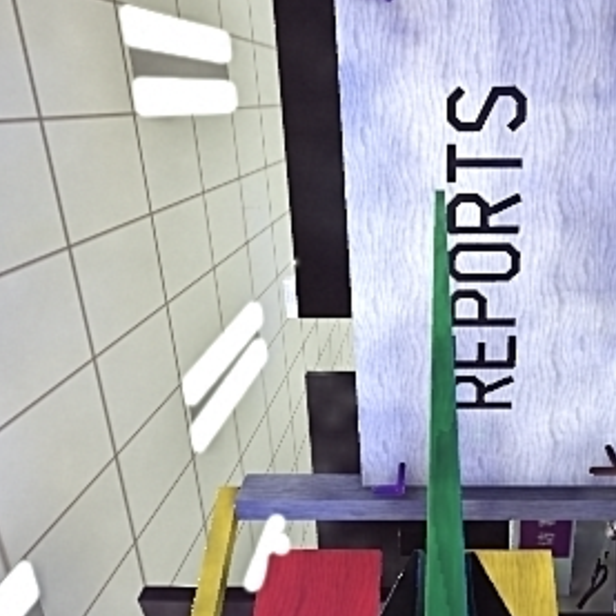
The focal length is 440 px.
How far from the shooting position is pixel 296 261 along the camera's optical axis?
0.78 metres

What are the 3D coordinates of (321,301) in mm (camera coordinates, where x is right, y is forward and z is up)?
(46, 797, 30)

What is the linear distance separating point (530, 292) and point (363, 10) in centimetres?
23.2

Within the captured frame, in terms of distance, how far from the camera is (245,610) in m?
0.58

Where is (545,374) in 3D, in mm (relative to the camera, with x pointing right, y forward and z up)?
(194, 331, -49)

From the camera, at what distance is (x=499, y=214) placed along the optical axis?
285mm

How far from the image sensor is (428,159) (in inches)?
11.14

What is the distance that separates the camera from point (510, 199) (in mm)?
278

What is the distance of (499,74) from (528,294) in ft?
0.53

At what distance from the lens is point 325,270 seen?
769mm

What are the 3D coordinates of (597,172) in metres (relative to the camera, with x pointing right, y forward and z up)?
(0.202, 0.250, 0.094)

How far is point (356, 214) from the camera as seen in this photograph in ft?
1.04

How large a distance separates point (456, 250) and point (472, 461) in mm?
189

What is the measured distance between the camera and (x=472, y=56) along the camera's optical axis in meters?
0.24

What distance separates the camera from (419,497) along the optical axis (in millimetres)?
402
